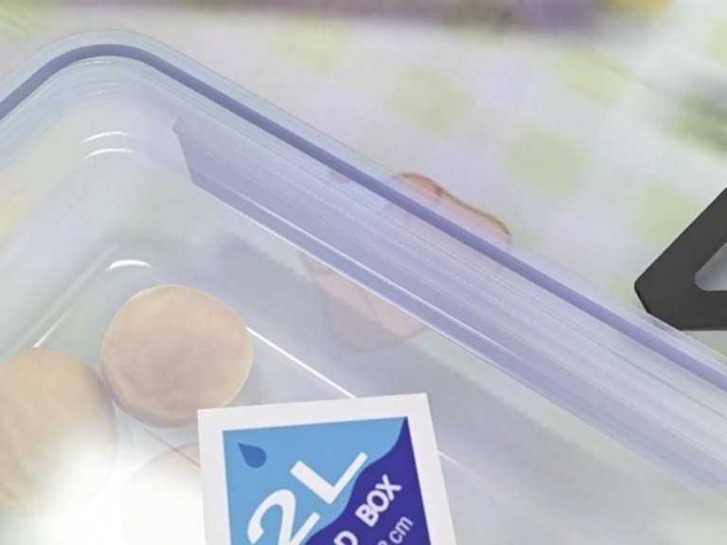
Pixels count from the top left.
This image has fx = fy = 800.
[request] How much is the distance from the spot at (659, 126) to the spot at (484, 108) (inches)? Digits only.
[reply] 2.5
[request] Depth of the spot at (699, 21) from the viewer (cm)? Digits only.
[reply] 31.7
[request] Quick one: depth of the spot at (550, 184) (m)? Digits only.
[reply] 0.269
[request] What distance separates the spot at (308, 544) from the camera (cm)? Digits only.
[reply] 12.4
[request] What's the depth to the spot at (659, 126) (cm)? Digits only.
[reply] 28.8
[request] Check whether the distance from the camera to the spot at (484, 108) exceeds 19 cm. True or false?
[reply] True.
